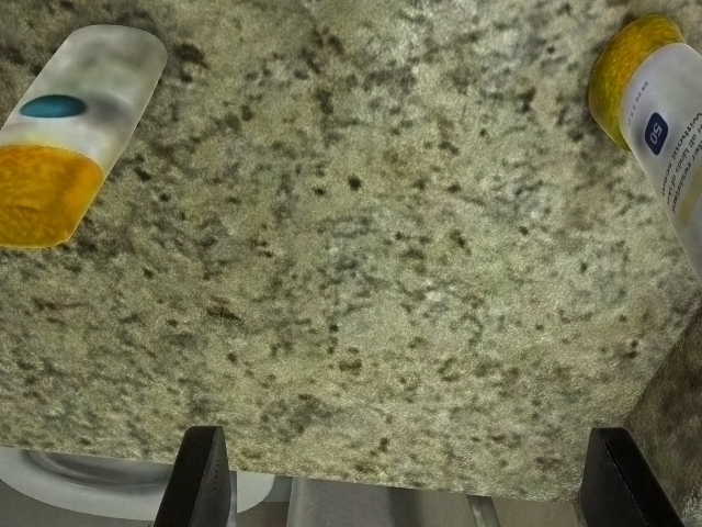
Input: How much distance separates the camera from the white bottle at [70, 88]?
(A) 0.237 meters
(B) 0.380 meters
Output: (A) 0.237 meters
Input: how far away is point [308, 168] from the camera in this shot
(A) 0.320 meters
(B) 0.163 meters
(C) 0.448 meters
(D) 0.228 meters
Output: (A) 0.320 meters
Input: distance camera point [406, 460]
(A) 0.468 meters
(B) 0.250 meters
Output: (A) 0.468 meters
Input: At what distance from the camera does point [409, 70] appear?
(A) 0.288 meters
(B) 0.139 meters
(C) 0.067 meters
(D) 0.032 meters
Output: (A) 0.288 meters
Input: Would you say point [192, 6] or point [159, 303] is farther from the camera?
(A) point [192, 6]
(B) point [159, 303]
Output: (B) point [159, 303]
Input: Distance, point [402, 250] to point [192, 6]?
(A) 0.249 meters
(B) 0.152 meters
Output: (B) 0.152 meters
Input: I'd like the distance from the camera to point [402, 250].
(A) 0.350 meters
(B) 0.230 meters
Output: (A) 0.350 meters
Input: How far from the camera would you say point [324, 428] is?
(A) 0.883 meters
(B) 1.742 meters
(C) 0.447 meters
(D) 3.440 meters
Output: (C) 0.447 meters
